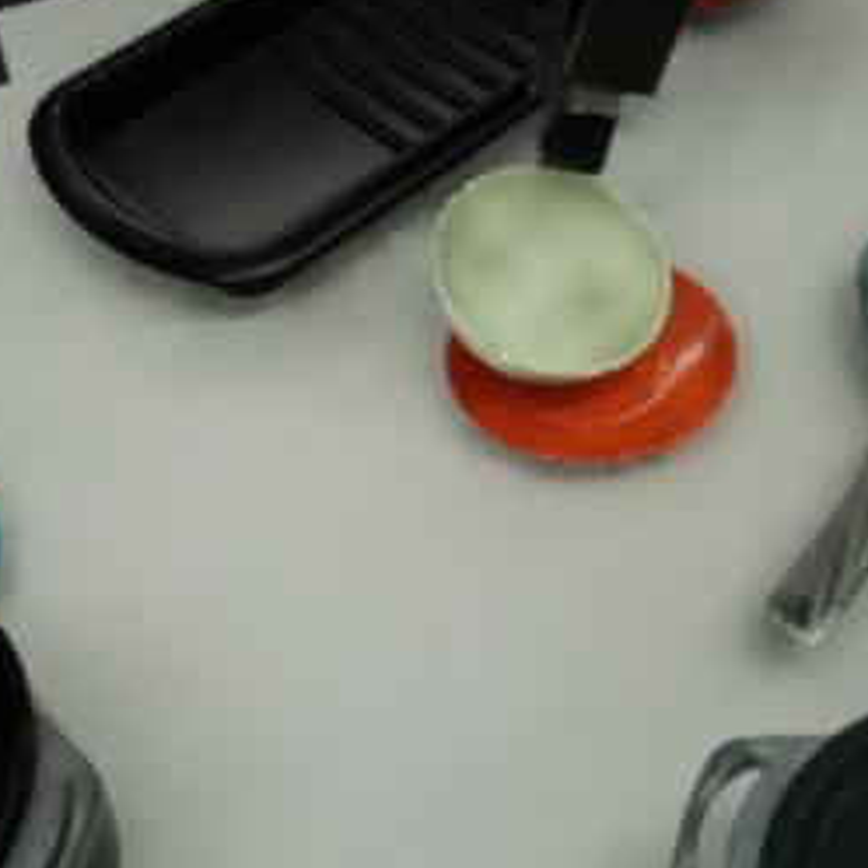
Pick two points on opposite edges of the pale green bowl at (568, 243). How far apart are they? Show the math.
Actual size ≈ 8.0 cm
Edge pixels: (434, 274), (672, 274)
Size in pixels = 672 − 434 = 238 px
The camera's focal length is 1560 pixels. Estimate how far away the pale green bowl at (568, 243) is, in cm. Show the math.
Depth = focal length × actual size / size in pixels = 1560 × 8.0 / 238 = 52.4 cm
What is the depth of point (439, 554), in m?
0.501
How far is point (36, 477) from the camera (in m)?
0.542
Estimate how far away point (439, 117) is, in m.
0.648
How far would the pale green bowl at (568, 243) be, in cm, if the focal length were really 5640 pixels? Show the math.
Depth = focal length × actual size / size in pixels = 5640 × 8.0 / 238 = 189.6 cm
